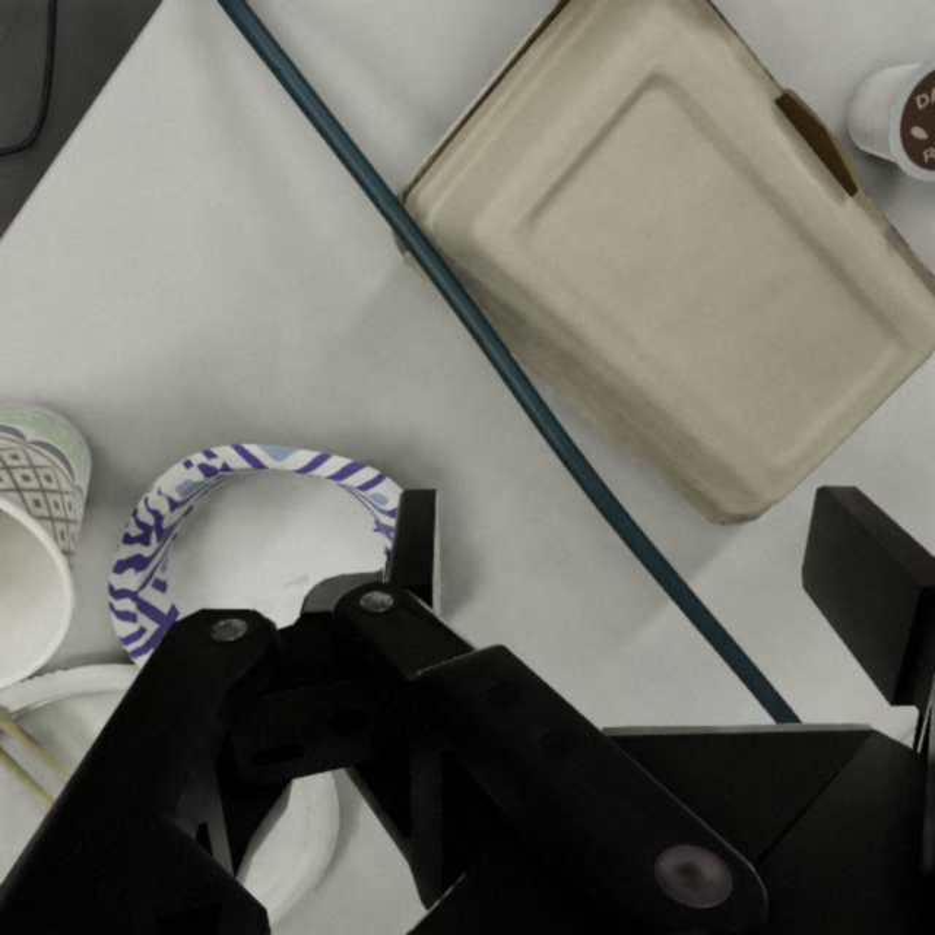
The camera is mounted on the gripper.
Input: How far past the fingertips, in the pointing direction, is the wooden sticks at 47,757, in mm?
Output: The wooden sticks at 47,757 is 216 millimeters ahead.
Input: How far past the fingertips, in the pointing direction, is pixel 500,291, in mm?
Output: Pixel 500,291 is 197 millimeters ahead.
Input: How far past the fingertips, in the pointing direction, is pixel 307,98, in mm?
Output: Pixel 307,98 is 204 millimeters ahead.
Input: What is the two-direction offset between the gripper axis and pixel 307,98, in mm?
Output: The gripper should go 83 millimeters to the left and 76 millimeters up.
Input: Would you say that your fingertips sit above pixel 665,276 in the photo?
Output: No.
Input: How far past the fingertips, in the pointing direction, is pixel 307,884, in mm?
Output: Pixel 307,884 is 239 millimeters ahead.
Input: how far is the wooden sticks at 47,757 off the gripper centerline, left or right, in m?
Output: Should be 0.239 meters to the left.
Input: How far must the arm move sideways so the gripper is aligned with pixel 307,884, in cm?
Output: 11.7 centimeters to the left, roughly.
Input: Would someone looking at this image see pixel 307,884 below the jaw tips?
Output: Yes.
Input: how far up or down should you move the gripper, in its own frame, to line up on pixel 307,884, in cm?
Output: Shift 35.4 centimeters down.
